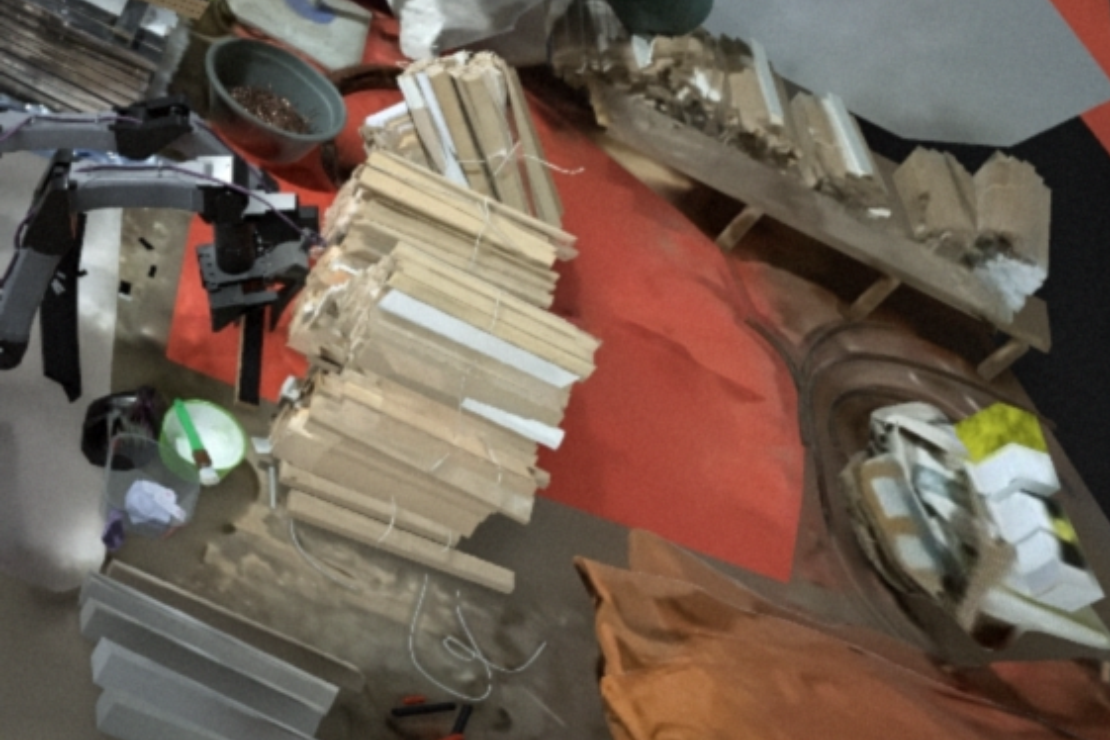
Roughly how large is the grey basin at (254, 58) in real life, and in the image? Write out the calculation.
Actual span ≈ 29.2 cm
Edge pixels: (206, 60), (325, 140)
Span in the image = sqrt((325 - 206)^2 + (140 - 60)^2) = 143 px
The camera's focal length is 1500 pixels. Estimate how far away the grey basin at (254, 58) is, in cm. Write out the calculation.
Depth = focal length * actual span / span in the image = 1500 * 29.2 / 143 = 306.3 cm
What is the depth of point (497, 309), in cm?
271.2
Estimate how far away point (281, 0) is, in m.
3.572
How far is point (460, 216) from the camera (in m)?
2.842
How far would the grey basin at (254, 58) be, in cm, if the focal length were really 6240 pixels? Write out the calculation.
Depth = focal length * actual span / span in the image = 6240 * 29.2 / 143 = 1274.2 cm
